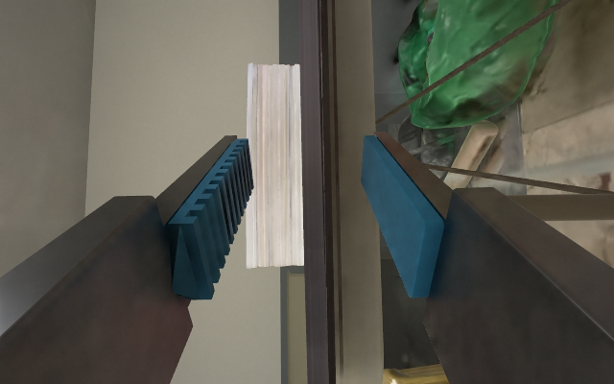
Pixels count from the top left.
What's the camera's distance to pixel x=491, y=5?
Around 842 millimetres
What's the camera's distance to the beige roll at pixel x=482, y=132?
Around 1075 millimetres
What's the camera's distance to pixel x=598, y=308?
Around 21 millimetres
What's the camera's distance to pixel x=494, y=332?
Around 31 millimetres
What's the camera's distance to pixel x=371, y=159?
Around 75 millimetres
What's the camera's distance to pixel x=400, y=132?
Around 1651 millimetres
